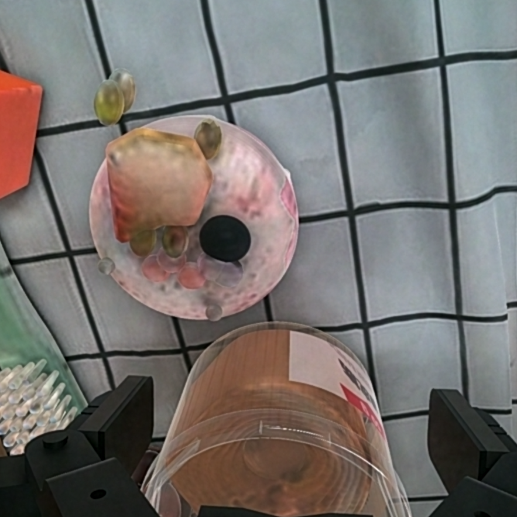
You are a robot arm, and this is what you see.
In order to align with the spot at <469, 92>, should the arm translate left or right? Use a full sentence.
For alignment with the spot at <469, 92>, the direction of travel is right.
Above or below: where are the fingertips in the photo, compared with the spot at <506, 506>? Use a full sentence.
The fingertips appear above the spot at <506, 506> in the photo.
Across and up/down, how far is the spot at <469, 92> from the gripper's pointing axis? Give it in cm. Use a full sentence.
The sideways and vertical offset from the gripper's axis to the spot at <469, 92> is 6.0 centimetres to the right and 10.1 centimetres up.
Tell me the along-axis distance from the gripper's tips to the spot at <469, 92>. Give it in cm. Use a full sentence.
Along the tool axis, the spot at <469, 92> sits beyond the tool tip by 1.8 centimetres.
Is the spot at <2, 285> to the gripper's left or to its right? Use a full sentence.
The spot at <2, 285> lies to the gripper's left.
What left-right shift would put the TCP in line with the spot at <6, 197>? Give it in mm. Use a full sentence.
Seen from the wrist camera, the spot at <6, 197> is offset from the fingertips by 112 millimetres to the left.
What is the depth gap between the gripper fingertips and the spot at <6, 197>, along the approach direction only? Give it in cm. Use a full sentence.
The remaining forward travel before the fingers are even with the spot at <6, 197> is 3.3 centimetres.
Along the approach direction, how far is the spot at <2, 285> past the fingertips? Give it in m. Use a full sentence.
Counting only the direction the gripper points, the spot at <2, 285> is ahead of the jaw tips by 0.034 metres.
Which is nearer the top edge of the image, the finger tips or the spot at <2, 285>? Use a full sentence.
The spot at <2, 285> is closer to the top edge than the finger tips.
